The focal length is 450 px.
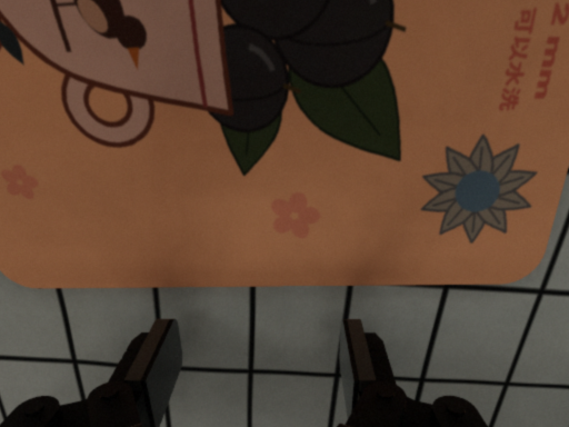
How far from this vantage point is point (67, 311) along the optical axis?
181 mm

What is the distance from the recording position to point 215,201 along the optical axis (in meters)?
0.16

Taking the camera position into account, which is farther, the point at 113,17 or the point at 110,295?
the point at 110,295

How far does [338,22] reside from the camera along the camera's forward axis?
14.3 cm

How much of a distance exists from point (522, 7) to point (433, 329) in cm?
11.4

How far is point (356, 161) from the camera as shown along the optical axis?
0.511 feet

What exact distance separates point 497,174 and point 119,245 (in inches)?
5.34

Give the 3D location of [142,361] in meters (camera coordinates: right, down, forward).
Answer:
(-0.044, 0.047, 0.137)

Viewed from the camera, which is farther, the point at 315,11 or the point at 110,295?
the point at 110,295

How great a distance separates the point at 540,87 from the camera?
0.483 ft

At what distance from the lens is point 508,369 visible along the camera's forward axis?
186 mm

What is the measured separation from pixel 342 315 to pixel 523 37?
0.362ft

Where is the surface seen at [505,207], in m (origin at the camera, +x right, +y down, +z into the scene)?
(0.078, -0.001, 0.160)

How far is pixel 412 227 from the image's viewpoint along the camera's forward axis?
0.16 m

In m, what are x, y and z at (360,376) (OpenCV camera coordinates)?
(0.023, 0.049, 0.128)

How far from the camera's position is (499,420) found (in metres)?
0.20

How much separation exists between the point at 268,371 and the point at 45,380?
0.327ft

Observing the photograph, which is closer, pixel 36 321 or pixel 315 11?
pixel 315 11

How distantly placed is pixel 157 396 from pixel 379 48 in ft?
0.42

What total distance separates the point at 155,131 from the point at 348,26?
6.8cm

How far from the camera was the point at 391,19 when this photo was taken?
0.468 ft
